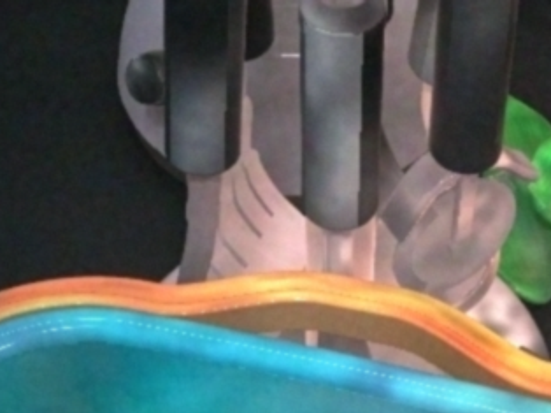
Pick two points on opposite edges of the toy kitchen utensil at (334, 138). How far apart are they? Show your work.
Real size ≈ 1.8 cm
Edge pixels: (301, 138), (380, 138)
Size in the image = 380 − 301 = 79 px
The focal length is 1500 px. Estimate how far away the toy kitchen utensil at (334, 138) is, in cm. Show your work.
Depth = focal length × real size ÷ size in the image = 1500 × 1.8 ÷ 79 = 34.2 cm
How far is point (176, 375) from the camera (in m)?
0.33
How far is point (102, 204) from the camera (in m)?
0.52
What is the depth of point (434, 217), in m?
0.38
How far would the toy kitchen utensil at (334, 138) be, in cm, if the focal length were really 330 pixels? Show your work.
Depth = focal length × real size ÷ size in the image = 330 × 1.8 ÷ 79 = 7.5 cm
